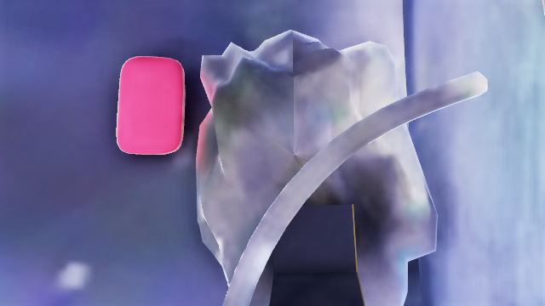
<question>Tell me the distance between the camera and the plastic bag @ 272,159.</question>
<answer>approx. 173 millimeters</answer>
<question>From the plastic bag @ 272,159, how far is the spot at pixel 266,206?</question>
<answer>approx. 18 millimeters</answer>
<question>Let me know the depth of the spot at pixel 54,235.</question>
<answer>approx. 217 millimeters</answer>
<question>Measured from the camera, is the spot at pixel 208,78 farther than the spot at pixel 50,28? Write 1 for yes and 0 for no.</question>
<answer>0</answer>
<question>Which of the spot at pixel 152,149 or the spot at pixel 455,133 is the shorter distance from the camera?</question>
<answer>the spot at pixel 455,133</answer>
